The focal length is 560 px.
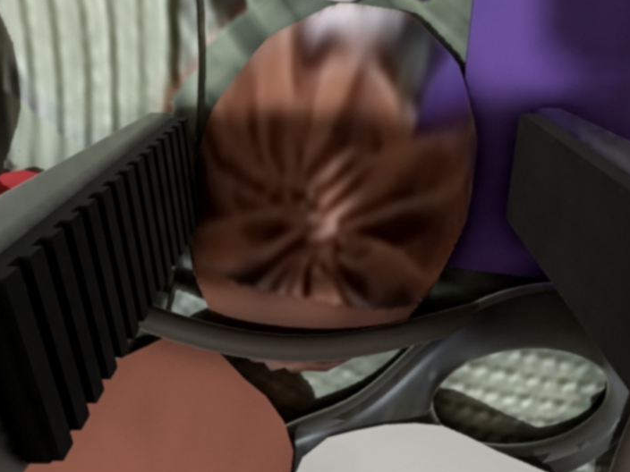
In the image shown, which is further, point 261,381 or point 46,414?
point 261,381

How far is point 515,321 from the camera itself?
108mm

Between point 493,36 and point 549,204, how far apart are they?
0.125 ft

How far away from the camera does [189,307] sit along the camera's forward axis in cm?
12.3

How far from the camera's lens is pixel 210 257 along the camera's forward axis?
108 millimetres

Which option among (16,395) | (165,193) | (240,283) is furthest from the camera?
(240,283)

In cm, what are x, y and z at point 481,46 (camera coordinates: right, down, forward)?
(3.1, -3.5, 10.5)

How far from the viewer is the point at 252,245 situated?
0.349 ft

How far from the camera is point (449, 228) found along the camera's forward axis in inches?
4.18

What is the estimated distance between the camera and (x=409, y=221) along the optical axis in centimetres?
10.5

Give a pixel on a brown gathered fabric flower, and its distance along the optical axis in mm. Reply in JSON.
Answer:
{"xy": [365, 141], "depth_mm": 101}

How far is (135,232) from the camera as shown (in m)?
0.08

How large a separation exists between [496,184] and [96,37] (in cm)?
8.2

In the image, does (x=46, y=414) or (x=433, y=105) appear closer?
(x=46, y=414)

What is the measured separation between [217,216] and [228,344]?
2.4 cm

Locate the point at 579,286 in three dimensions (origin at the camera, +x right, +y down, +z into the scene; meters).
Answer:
(0.036, 0.007, 0.073)

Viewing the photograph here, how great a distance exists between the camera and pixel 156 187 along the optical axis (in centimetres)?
8.4

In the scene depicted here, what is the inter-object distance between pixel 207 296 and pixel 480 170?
59mm
